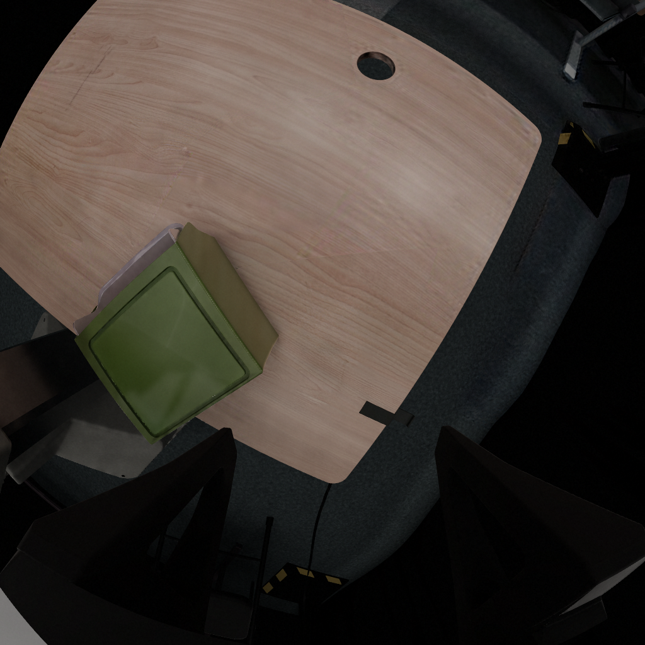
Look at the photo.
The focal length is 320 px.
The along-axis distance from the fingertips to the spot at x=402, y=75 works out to 0.33 m.
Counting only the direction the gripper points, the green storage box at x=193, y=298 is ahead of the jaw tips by 0.13 m.
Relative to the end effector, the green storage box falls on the left.
